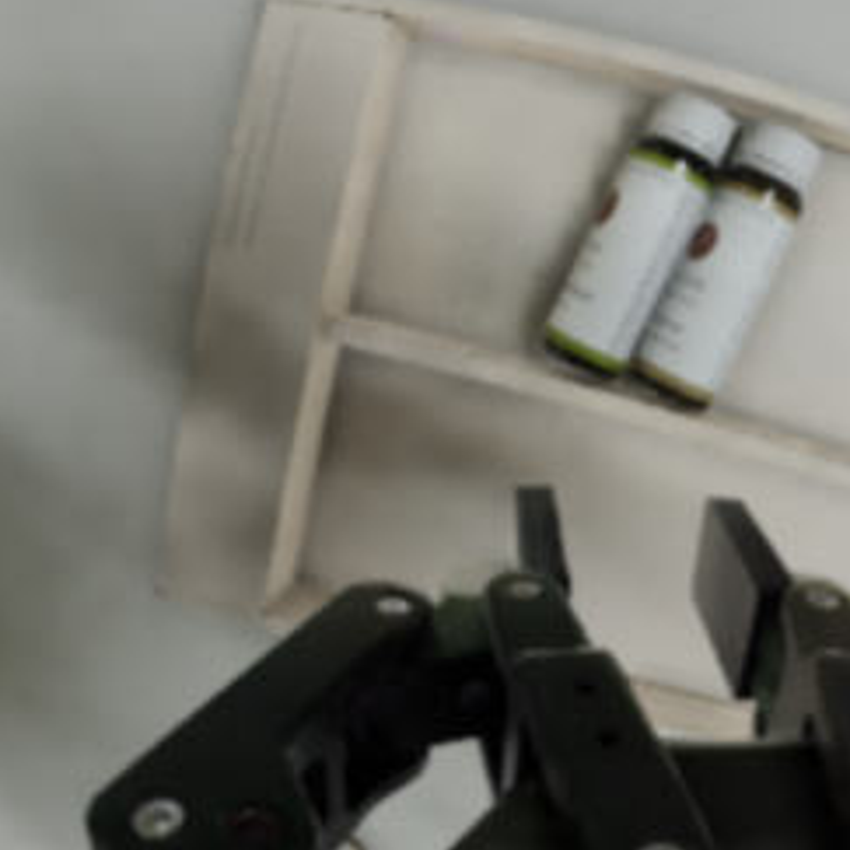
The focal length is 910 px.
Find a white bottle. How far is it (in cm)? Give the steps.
Location: (701, 344)
Opposite edges: (679, 260), (762, 300)
Apparent span = √((762 − 679)² + (300 − 260)²) = 92 px
Physical span ≈ 2.4 cm
Distance from the camera = focal length × physical span / apparent span = 910 × 2.4 / 92 = 23.7 cm
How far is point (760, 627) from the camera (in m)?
0.14
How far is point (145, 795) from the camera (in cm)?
8.4
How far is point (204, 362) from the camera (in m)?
0.24
